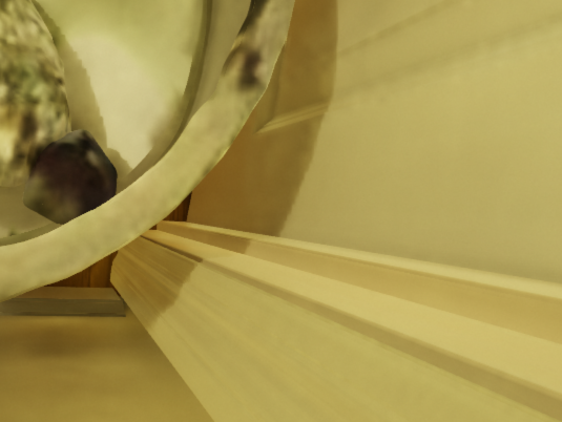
Input: What is the distance between the camera and the surface at 533,408? Roughly is fine. Answer in a sentence.
Output: It's about 14 cm away.
Input: What is the true 3D distance from the surface at 533,408 to the surface at 236,46? Roughly is fine. Answer in a sentence.
Output: I'd say 23 cm.
Input: Out of the surface at 236,46 and the surface at 263,160, which one is the farther away? Tell me briefly.
Output: Looks like the surface at 263,160.
Input: Please report the distance between the lens and the surface at 45,167. Roughly is fine. Tell me briefly.
Output: 34 cm, roughly.
Input: What's the front-to-back distance from the surface at 471,360 to the surface at 492,86, relative to the camera? Roughly is fine. Answer in a sentence.
Output: The surface at 492,86 is farther by 13 cm.
